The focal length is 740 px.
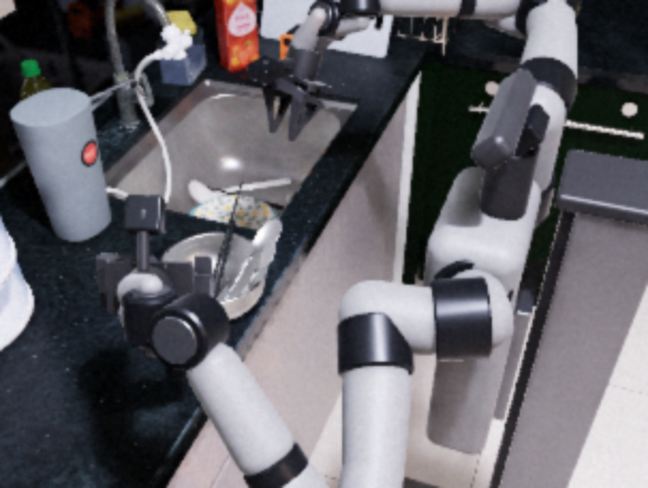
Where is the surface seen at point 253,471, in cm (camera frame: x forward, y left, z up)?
(68.8, 6.7, -21.7)

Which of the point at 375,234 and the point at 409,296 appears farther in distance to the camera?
the point at 375,234

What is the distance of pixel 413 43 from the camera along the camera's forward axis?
202.9 cm

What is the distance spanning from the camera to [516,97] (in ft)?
2.80

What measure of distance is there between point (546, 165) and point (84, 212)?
2.644ft

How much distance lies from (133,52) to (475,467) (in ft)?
4.55

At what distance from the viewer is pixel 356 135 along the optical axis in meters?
1.66

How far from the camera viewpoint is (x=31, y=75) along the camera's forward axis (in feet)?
4.39

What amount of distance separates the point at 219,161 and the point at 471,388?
1140 mm

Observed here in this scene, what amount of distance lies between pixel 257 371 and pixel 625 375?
1.38m

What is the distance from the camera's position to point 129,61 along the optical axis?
69.89 inches

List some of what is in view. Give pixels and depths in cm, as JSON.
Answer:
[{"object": "tall grey container", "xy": [75, 174], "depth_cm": 128.2}, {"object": "red peach soap bottle", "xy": [234, 48], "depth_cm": 187.0}]

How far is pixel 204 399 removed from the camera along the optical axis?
69.1 centimetres

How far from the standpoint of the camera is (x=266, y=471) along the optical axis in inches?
26.90

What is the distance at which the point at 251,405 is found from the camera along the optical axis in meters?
0.69

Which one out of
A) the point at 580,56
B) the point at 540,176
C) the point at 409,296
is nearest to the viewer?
the point at 409,296

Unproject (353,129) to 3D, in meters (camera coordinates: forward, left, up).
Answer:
(1.681, -0.067, 0.255)

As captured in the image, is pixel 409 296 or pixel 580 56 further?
pixel 580 56
